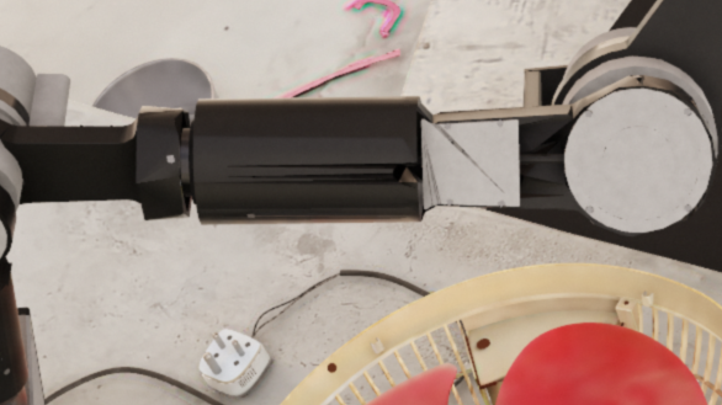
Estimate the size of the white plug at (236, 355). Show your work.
Real span ≈ 4.7 cm
Opposite edges: (219, 390), (246, 336)
Span in pixels = √((246 − 219)² + (390 − 336)²) = 60 px
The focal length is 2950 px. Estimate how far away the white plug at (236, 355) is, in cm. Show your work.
Depth = focal length × real span ÷ span in pixels = 2950 × 4.7 ÷ 60 = 231.1 cm
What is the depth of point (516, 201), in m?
1.456
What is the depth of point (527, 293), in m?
2.078
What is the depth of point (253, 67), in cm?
305.6
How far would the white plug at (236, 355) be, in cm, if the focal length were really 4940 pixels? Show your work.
Depth = focal length × real span ÷ span in pixels = 4940 × 4.7 ÷ 60 = 387.0 cm
